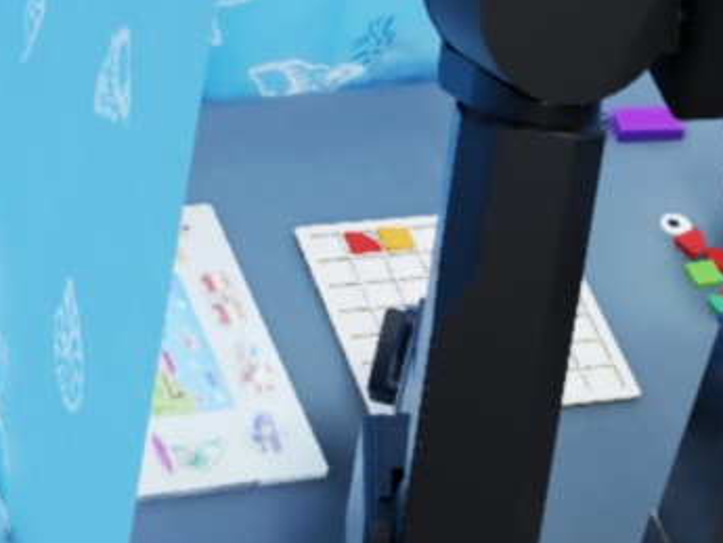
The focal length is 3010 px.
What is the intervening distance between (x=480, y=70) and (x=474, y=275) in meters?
0.117

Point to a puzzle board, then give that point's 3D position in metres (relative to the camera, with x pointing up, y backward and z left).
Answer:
(214, 399), at (-0.095, -2.238, 0.109)

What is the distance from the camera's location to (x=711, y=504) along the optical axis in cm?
189.0

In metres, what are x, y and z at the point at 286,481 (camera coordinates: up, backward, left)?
(-0.153, -2.195, 0.055)

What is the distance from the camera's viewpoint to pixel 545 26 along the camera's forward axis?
1693mm

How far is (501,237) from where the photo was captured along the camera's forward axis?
172.4 cm

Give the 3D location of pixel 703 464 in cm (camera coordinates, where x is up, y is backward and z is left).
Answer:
(-12.1, -189.8, -21.5)

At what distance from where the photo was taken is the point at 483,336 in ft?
5.702

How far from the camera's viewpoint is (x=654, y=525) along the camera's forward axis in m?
1.971

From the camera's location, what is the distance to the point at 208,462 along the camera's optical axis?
218.9 cm

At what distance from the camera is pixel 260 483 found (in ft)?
7.177

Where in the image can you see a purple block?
[652,120]

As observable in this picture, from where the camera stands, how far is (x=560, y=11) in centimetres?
169.3

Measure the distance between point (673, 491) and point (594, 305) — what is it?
458 mm
